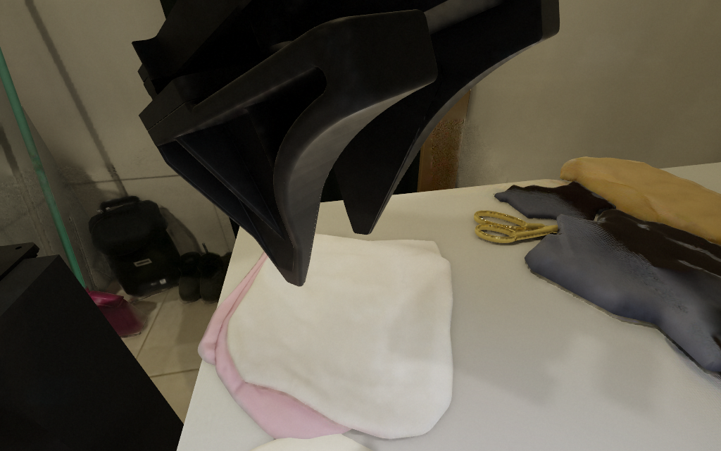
1. I want to know how far the black boot seen at column 212, row 292 is from the camera. (Unit: centimeters)
126.6
2. Depth-wise, which is further back, the dark cloth seen at column 685, row 291 or the black bag seen at column 130, row 225?
black bag
3. What's the spatial distance between the dark cloth seen at column 685, row 291 and the pink broom seen at column 122, row 325 (centimeters)?
147.1
4. how far apart the black boot seen at column 212, row 292 and the black bag seen at column 130, row 225
(Unit: centimeters)
39.3
